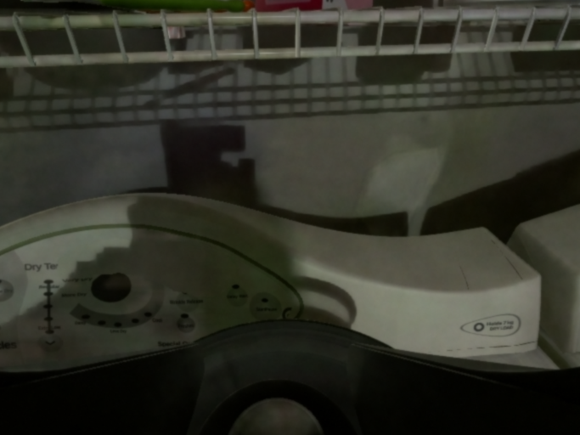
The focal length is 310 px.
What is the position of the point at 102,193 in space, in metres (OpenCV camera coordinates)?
(-0.333, -0.042, 0.546)

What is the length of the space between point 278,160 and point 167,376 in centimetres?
52.3

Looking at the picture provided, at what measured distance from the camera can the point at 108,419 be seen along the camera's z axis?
4.6cm

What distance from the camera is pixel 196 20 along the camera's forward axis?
0.18 metres

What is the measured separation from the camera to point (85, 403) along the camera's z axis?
0.135ft

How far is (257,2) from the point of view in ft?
0.92

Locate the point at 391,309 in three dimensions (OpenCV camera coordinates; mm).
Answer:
(102, 94, 315)

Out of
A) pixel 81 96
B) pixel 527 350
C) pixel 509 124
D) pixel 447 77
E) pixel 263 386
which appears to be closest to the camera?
pixel 263 386

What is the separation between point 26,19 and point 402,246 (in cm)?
38.3

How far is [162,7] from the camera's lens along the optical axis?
200 mm

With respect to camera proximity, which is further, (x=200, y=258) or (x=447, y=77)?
(x=447, y=77)

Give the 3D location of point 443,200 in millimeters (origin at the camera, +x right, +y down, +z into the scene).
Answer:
(329, -36, 677)

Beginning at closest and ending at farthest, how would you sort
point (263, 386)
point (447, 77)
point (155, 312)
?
point (263, 386) → point (155, 312) → point (447, 77)

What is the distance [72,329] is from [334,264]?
0.26 meters

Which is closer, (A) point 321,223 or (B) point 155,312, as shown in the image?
(B) point 155,312

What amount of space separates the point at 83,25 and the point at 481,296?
394 millimetres

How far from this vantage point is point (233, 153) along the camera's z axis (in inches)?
21.73

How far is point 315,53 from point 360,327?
9.82 inches

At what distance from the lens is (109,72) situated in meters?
0.46

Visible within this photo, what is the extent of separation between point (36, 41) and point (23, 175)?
0.21m

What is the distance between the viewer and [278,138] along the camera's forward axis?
0.55 metres

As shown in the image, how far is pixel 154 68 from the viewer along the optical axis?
1.536 feet

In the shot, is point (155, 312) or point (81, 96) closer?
point (155, 312)
